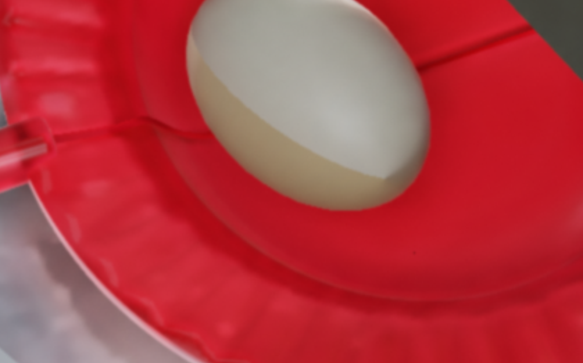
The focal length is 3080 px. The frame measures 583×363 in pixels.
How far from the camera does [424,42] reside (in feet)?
2.041

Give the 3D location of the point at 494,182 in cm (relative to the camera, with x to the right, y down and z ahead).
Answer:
(4.0, 0.0, 60.9)

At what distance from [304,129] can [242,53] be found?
0.065 feet

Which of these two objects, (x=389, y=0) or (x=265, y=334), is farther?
(x=389, y=0)

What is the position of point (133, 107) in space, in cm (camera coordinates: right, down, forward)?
(-3.0, -1.4, 59.1)

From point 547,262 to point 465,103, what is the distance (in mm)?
43

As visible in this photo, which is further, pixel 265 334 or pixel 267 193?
pixel 267 193

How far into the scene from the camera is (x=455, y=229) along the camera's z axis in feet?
1.982

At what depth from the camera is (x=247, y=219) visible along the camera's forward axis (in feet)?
1.960

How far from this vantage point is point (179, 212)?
1.908 ft

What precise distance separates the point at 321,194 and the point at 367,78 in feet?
0.082

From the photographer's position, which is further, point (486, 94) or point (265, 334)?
point (486, 94)

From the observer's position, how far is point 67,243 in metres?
0.574

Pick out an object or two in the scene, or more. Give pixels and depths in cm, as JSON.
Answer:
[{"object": "egg", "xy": [307, 128], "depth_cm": 57.4}]

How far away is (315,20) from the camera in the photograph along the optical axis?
579 mm

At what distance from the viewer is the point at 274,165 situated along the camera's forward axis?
58.3 cm

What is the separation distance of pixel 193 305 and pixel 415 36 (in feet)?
0.284

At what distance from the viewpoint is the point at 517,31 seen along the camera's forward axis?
62.3 cm
